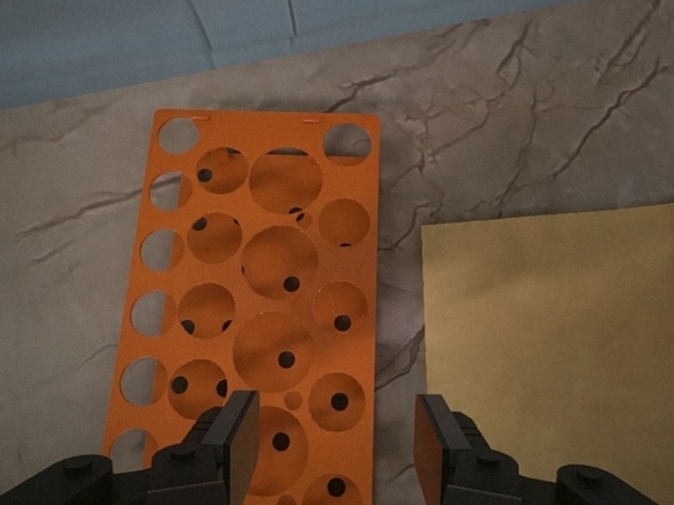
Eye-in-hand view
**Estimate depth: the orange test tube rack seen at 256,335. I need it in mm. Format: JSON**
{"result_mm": 243}

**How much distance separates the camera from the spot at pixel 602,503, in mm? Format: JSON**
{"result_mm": 92}

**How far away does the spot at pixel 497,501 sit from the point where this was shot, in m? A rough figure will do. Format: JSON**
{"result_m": 0.08}

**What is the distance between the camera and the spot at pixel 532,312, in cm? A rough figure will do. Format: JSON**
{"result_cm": 25}

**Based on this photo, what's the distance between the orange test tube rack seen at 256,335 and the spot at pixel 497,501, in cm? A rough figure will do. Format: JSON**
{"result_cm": 17}

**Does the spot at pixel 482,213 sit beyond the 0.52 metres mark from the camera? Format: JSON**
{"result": false}

